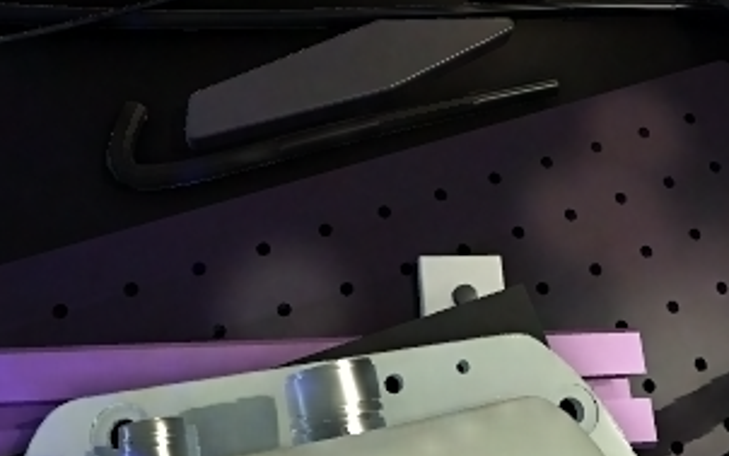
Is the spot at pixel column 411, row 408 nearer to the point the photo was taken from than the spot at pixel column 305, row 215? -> Yes.
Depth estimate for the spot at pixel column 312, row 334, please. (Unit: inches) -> About 11.1 inches.
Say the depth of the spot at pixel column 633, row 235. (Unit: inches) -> About 12.3 inches.
